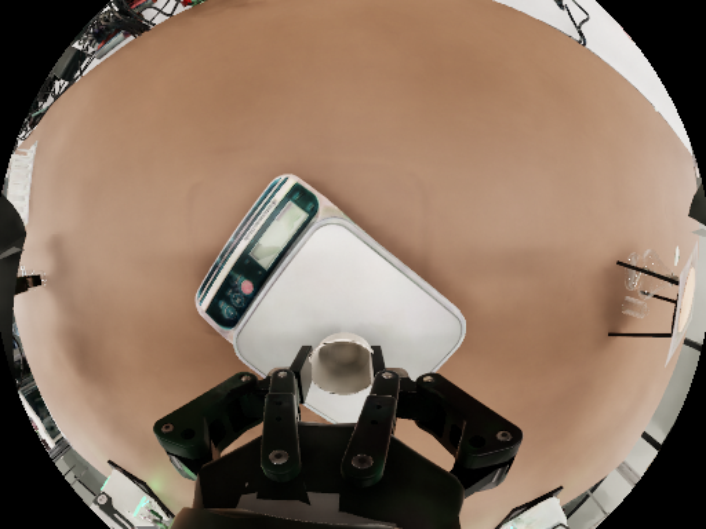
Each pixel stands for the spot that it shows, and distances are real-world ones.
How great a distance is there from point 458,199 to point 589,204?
0.641ft

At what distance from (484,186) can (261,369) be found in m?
0.25

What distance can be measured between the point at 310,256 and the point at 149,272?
0.663ft

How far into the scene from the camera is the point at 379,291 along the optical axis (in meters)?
0.17

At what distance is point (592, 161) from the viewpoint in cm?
18.9

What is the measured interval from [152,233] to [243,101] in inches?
6.62

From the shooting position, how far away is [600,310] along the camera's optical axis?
0.701 feet

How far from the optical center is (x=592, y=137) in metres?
0.18

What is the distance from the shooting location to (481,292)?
21.0cm

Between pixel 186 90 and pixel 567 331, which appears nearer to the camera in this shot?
pixel 186 90

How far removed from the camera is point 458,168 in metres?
0.20

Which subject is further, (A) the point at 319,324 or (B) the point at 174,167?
(B) the point at 174,167

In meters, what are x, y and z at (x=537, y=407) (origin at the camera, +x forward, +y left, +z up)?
(0.231, -0.251, -0.194)

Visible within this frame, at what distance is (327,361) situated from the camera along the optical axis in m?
0.17

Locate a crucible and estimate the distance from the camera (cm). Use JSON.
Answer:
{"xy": [337, 364], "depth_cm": 16.9}

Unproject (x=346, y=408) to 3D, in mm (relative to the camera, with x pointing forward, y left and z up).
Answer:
(182, 5, -120)

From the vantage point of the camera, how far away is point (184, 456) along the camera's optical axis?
0.06m
